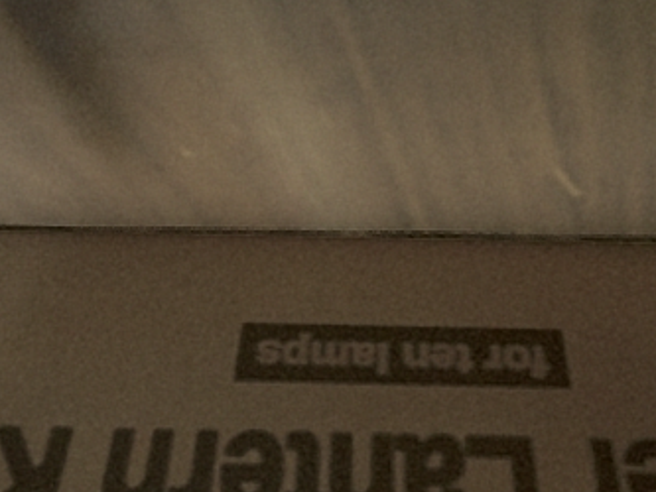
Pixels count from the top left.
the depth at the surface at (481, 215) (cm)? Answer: Maybe 10.5 cm.
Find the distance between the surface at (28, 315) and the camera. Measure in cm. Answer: About 10.0 cm.
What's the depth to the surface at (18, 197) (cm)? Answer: The surface at (18, 197) sits about 10.7 cm away.
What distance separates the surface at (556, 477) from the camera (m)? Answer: The camera is 0.082 m from the surface at (556, 477).
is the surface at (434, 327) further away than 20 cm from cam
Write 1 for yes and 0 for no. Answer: 0
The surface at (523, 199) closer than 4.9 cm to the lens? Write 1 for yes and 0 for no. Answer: 0
